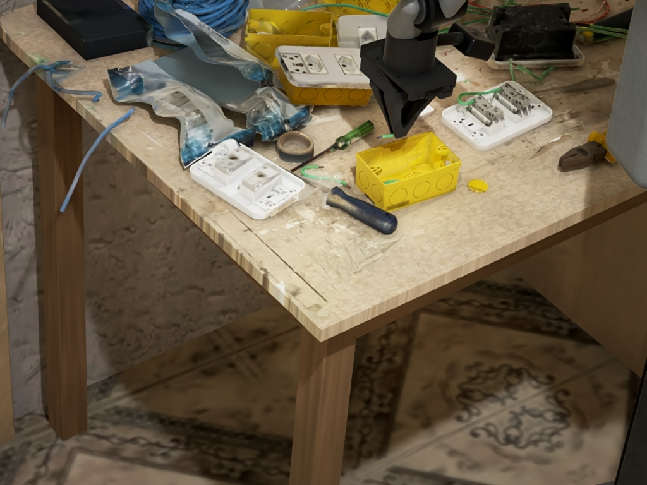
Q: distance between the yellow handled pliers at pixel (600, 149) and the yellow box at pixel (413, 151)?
roughly 0.23 m

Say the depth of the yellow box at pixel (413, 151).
Around 2.11 m.

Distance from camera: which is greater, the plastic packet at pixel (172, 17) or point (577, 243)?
I think point (577, 243).

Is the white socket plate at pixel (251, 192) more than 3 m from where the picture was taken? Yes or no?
No

